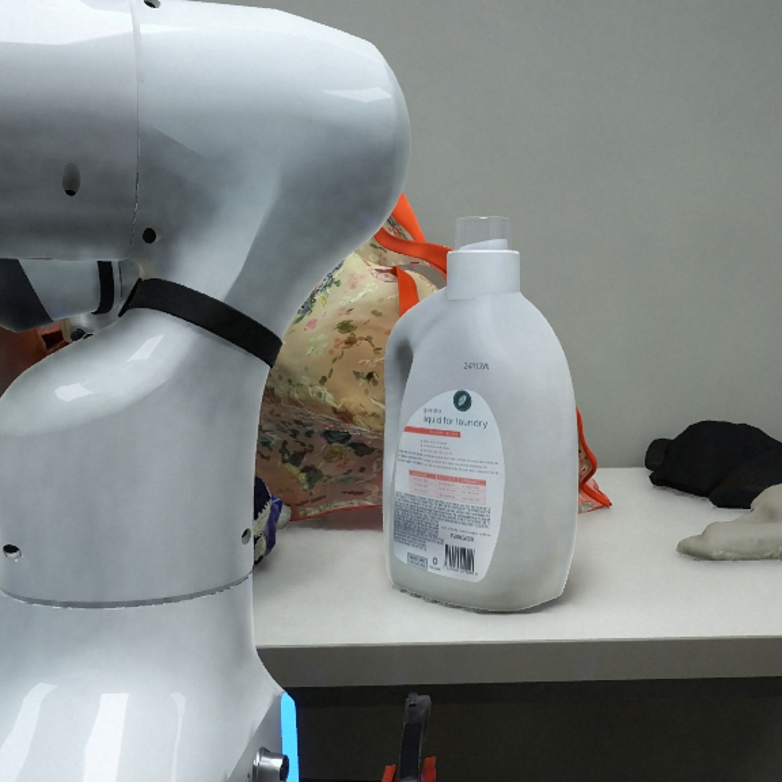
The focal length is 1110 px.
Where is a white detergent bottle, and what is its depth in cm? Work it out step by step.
Pixel: (507, 490)
Endpoints: (480, 249), (480, 609)
Apparent size = 609 - 249 = 360 px
Real size ≈ 27.4 cm
Distance = focal length · real size / apparent size = 1110 · 27.4 / 360 = 84.5 cm
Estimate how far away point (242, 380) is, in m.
0.460
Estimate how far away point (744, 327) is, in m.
1.544
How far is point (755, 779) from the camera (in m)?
1.604
